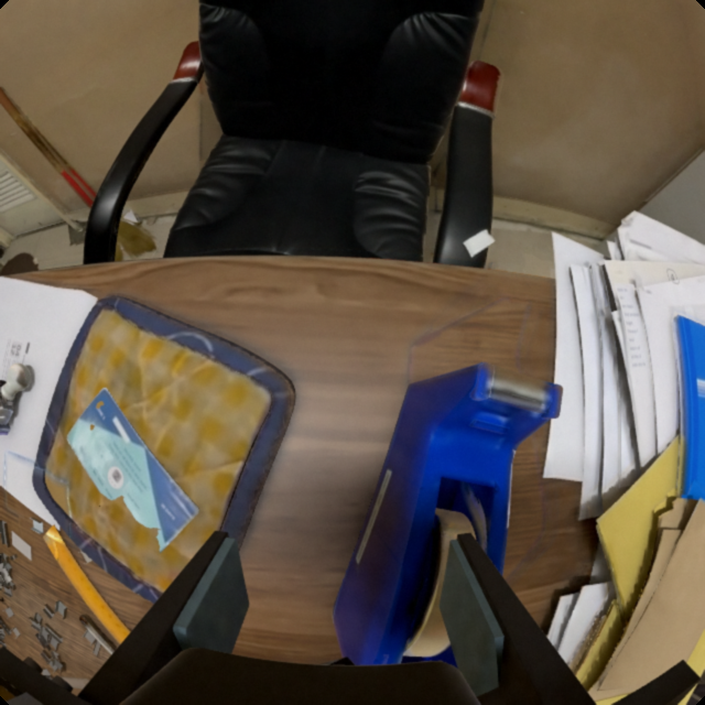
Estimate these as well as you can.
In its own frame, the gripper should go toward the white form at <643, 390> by 240 mm to the right and 29 mm up.
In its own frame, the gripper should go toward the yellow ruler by 263 mm to the left and 111 mm down.
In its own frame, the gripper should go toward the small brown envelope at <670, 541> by 247 mm to the right and 82 mm down.
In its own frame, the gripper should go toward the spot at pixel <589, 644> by 195 mm to the right and 174 mm down.
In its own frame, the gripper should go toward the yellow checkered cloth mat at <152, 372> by 142 mm to the left and 44 mm up.
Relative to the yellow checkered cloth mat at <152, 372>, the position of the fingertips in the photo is lower.
